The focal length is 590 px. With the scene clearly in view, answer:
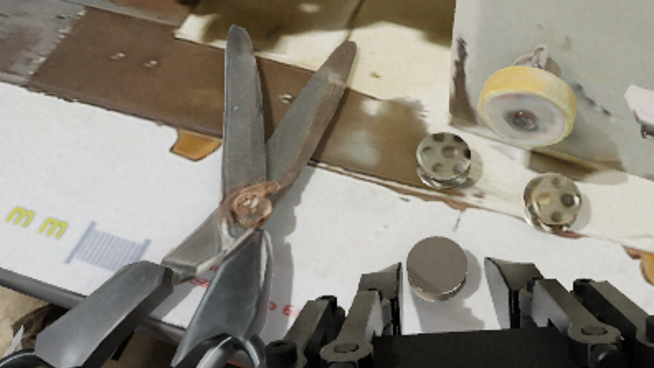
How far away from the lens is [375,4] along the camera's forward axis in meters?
0.320

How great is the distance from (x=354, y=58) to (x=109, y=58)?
126 millimetres

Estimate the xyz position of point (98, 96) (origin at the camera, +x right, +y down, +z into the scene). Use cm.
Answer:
(-11.0, -4.3, 31.4)

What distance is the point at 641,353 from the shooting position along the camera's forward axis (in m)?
0.111

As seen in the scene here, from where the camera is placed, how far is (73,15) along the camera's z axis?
0.347 m

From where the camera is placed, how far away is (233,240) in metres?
0.254

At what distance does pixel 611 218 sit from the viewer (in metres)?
0.237

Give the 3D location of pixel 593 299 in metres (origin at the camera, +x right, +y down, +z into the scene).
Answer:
(0.067, 0.029, 0.142)

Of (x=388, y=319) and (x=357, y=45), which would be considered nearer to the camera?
(x=388, y=319)

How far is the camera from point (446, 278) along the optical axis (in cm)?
22.6

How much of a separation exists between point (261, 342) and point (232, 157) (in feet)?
0.281

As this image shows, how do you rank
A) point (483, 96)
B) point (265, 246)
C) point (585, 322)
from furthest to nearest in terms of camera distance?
point (265, 246), point (483, 96), point (585, 322)

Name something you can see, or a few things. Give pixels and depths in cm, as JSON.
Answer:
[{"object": "yellow rimmed wheel", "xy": [524, 108], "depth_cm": 20.9}, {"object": "dark grey scissors", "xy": [80, 349], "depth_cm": 23.7}]

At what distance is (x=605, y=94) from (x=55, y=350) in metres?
0.228

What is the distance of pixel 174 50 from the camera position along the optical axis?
0.323 meters

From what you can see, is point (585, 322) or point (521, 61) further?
point (521, 61)

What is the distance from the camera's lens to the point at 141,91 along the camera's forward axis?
1.023ft

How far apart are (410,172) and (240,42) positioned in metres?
0.116
